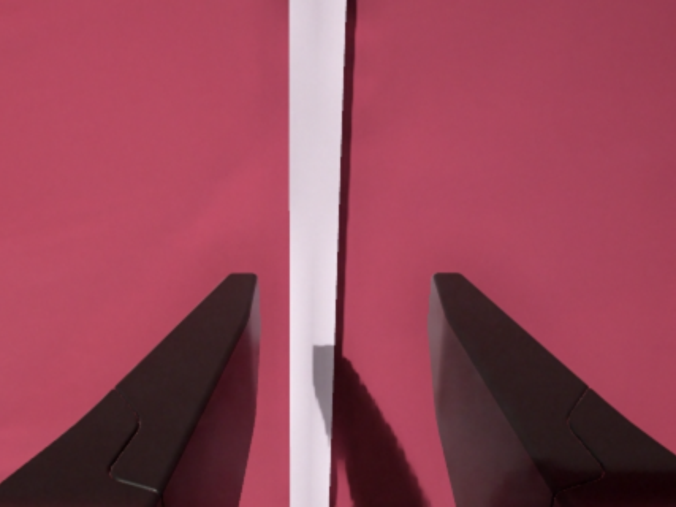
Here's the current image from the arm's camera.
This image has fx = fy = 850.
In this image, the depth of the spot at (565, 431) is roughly 8.3 centimetres.
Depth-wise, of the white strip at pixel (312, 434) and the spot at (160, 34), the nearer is the spot at (160, 34).
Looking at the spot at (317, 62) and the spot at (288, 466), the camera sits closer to the spot at (317, 62).
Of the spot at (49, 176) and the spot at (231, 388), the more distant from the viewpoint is the spot at (49, 176).
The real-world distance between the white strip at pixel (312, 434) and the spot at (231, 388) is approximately 6.4 centimetres.
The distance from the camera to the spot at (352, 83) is 12.7 centimetres.
